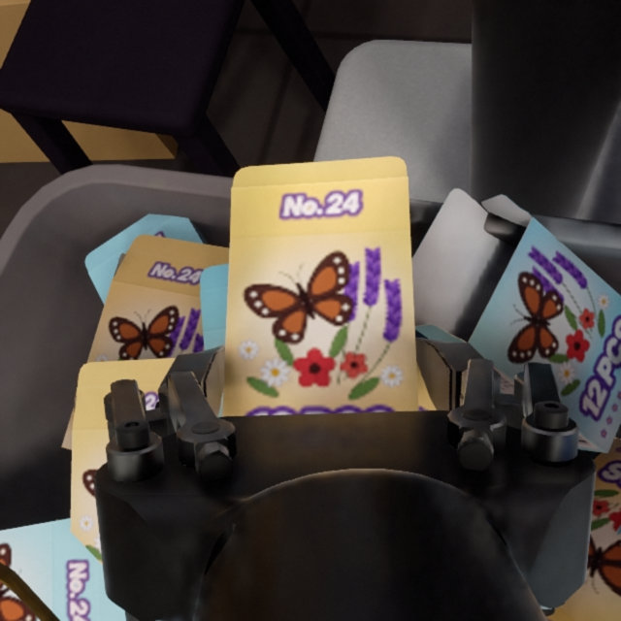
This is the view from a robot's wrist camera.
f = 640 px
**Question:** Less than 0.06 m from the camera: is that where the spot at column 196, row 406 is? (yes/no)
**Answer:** no

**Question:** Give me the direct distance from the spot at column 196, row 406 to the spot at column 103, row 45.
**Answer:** 0.737 m

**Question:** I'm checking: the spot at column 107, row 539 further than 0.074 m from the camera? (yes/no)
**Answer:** yes

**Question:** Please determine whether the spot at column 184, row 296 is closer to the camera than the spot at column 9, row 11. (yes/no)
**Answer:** yes

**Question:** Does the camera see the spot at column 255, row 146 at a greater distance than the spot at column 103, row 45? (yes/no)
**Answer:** yes

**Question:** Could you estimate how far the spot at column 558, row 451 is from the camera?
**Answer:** 0.115 m

